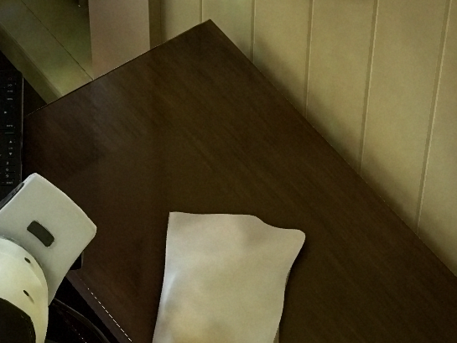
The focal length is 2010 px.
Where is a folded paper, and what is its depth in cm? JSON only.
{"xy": [203, 272], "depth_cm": 172.8}
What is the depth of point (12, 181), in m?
1.757
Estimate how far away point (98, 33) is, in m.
2.195
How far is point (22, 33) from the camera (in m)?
2.361
